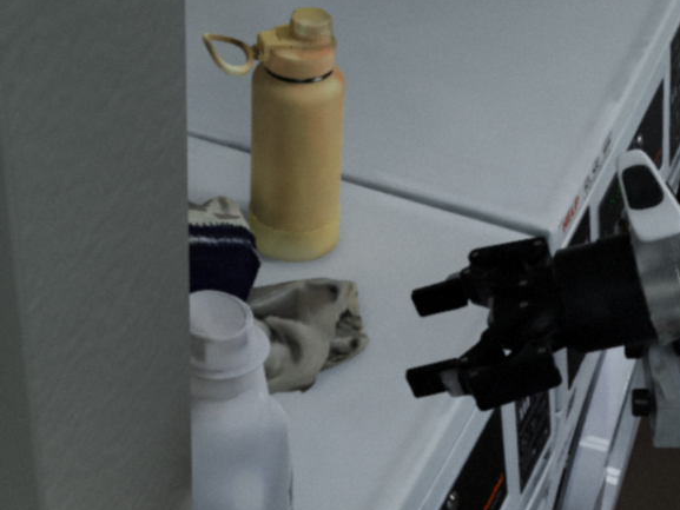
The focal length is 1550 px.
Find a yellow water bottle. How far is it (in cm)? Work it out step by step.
Position in the image: (286, 185)
Edge pixels: (251, 161), (341, 164)
Size in pixels = √((341 − 251)² + (164 − 161)²) = 90 px
Physical size ≈ 9.0 cm
Depth = focal length × physical size ÷ size in pixels = 1550 × 9.0 ÷ 90 = 155.0 cm
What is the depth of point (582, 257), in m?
1.035
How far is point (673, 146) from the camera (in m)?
2.194
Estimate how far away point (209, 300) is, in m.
1.066
